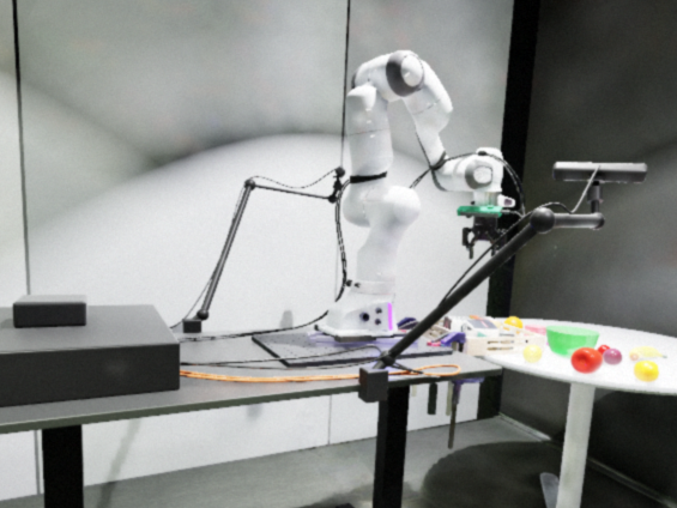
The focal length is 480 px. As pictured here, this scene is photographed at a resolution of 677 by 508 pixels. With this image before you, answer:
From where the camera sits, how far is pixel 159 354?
862mm

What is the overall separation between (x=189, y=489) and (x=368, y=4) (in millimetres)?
2256

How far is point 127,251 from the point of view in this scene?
6.353 feet

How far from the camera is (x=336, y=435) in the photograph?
2377 mm

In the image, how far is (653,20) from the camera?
2.156 m

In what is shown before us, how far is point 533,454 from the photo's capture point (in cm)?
234.9

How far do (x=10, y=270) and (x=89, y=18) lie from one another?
931 millimetres

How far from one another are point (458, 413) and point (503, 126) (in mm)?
1661

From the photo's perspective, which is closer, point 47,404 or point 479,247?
point 47,404

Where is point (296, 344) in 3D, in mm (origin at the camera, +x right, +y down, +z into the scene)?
(-104, 243, 1239)

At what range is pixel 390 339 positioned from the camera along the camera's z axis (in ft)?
4.078

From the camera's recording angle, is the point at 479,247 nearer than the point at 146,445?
No

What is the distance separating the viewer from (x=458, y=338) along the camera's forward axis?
1.283m

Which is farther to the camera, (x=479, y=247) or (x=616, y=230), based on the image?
(x=479, y=247)

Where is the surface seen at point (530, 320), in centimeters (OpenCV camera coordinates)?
(86.1, 30.9, 208.5)

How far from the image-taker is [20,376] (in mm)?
775

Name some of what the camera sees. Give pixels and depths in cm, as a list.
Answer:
- green bowl (560, 346): 136.5 cm

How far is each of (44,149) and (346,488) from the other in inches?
68.27
